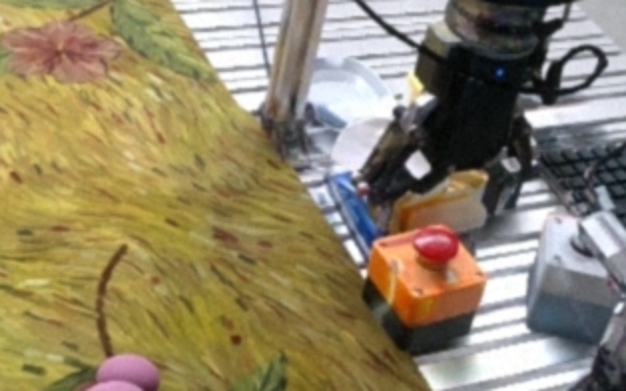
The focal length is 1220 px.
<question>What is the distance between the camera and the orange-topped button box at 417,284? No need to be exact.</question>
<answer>From the viewpoint of this photo, the orange-topped button box at 417,284 is 1.0 m away.</answer>
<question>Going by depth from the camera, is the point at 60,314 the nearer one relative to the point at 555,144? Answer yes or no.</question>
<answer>Yes</answer>
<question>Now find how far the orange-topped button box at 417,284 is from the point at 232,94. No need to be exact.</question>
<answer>The straight-line distance between the point at 232,94 and the orange-topped button box at 417,284 is 0.4 m.</answer>
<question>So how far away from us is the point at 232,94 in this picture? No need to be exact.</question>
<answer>The point at 232,94 is at a depth of 1.3 m.</answer>
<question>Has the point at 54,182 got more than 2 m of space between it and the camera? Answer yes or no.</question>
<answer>No</answer>
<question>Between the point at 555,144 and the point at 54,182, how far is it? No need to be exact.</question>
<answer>The real-world distance between the point at 54,182 and the point at 555,144 is approximately 0.5 m.</answer>
